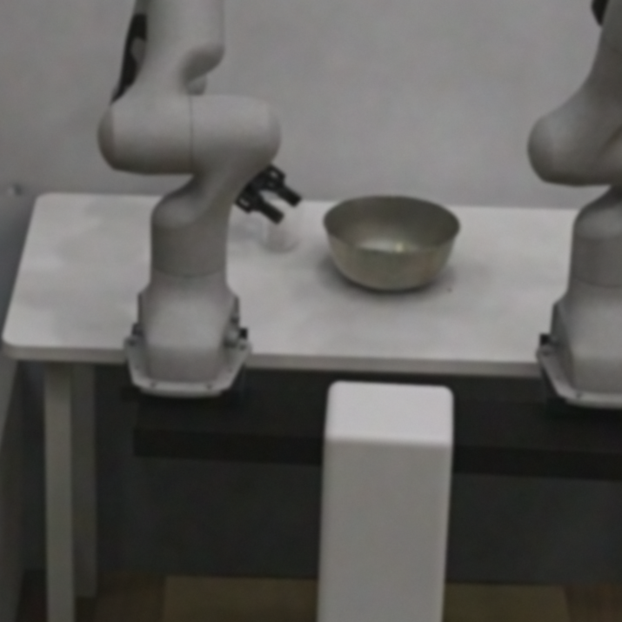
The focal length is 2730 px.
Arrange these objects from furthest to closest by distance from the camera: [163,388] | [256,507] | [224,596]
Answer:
[256,507] → [224,596] → [163,388]

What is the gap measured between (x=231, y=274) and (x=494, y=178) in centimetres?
53.0

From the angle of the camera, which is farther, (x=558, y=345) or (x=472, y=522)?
(x=472, y=522)

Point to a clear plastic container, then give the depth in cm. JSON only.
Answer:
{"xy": [294, 217], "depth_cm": 437.6}

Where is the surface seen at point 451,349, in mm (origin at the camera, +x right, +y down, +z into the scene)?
(212, 58, 4108)

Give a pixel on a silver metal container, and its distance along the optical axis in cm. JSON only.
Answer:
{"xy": [377, 217], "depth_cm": 439.5}

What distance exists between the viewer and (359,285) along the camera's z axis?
4.30 metres

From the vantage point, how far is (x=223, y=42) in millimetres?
3848

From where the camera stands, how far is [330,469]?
3.63 m

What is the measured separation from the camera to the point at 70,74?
449.6cm

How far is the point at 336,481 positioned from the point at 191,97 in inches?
23.18

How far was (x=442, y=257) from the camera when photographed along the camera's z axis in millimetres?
4252

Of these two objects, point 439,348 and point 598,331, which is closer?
point 598,331

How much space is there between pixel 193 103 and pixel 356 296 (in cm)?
58.3

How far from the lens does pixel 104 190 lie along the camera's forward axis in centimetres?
458.7

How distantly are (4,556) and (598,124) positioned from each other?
136.6cm

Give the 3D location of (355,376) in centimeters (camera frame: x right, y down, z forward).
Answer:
(7.7, 11.3, 474.2)

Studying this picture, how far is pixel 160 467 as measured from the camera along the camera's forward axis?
189.80 inches

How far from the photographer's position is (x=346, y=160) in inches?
179.69
